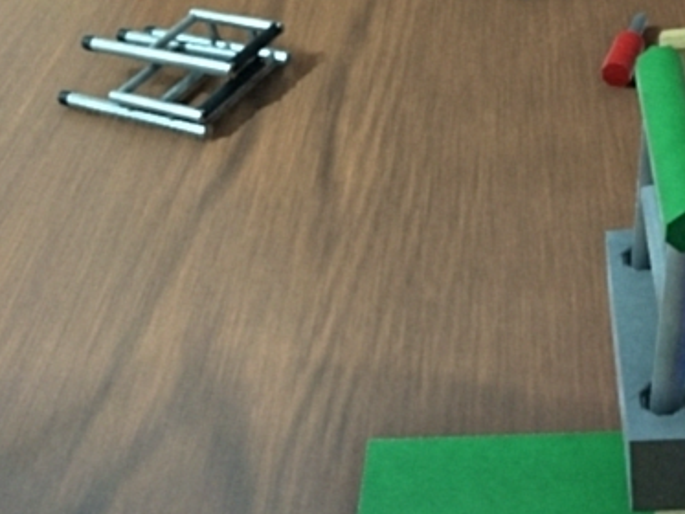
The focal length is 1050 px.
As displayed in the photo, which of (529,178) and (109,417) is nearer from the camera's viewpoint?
(109,417)

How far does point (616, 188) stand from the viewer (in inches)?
16.53

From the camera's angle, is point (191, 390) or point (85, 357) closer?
point (191, 390)

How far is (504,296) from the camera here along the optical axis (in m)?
0.39

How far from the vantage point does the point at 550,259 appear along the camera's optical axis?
396 mm

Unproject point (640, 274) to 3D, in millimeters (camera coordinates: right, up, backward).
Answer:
(79, -5, -275)

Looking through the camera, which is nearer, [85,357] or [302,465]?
[302,465]

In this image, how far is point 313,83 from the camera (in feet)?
1.74

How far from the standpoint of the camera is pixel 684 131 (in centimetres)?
21.8

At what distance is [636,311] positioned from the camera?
26.6cm

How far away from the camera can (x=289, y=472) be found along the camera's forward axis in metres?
0.35

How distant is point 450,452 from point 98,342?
15.5cm

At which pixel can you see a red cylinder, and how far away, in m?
[627, 54], 0.469 m

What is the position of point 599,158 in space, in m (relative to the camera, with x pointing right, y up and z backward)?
(0.108, 0.041, -0.436)

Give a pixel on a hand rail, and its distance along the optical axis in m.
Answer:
(682, 177), 0.207 m

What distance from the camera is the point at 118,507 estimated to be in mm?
350

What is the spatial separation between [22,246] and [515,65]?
0.24 m

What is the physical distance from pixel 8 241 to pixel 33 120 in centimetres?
10.3

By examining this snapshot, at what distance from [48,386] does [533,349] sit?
18.1cm
